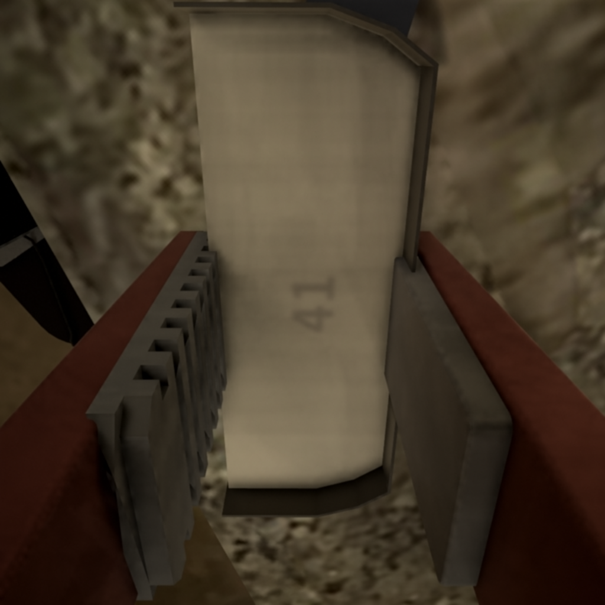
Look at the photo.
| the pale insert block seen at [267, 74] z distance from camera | 5.4 centimeters. |
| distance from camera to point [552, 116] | 12.0 centimeters. |
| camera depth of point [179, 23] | 11.3 centimeters. |
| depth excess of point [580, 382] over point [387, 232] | 8.8 centimeters. |
